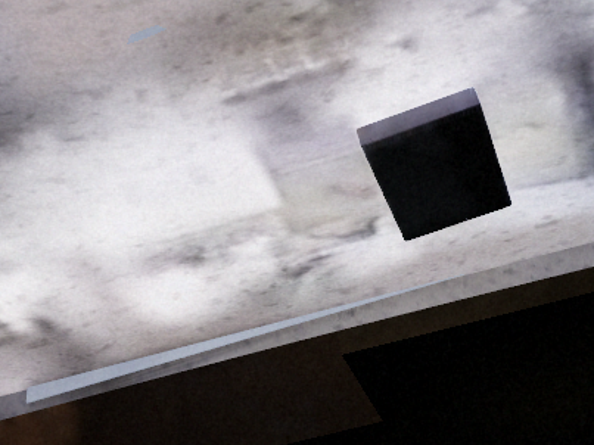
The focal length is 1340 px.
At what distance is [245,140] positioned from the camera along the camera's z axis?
81.2cm

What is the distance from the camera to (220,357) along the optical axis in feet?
3.318

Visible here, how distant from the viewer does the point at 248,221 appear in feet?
2.913

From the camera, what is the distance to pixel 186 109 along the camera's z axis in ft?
2.553

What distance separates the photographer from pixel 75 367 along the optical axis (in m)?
1.027

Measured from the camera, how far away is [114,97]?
759 millimetres

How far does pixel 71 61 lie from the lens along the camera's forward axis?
2.386 feet

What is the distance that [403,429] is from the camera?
1153 millimetres

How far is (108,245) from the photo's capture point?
0.888 meters
